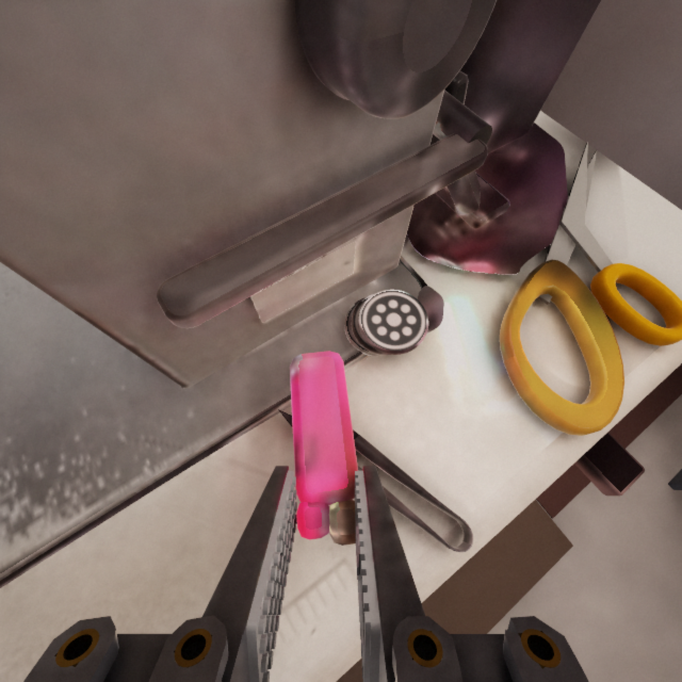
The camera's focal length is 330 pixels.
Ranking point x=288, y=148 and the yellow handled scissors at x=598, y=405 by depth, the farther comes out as the yellow handled scissors at x=598, y=405.
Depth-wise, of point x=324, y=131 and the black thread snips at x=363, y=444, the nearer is point x=324, y=131.
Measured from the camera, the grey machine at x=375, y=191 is 0.114 m away.
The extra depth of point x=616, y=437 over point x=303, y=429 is 0.781 m.
